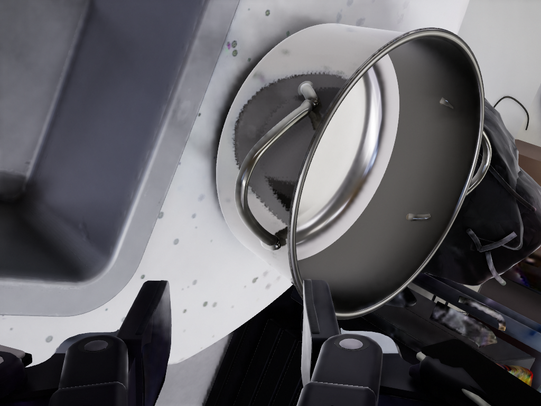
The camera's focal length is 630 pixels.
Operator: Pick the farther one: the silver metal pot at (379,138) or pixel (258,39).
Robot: The silver metal pot at (379,138)
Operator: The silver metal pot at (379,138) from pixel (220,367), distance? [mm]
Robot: 982 millimetres
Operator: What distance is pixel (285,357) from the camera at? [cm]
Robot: 116.9 centimetres
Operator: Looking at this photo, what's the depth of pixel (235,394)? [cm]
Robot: 128.5 centimetres
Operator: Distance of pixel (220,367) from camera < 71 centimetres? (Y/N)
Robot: N
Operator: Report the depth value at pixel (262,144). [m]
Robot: 0.212 metres
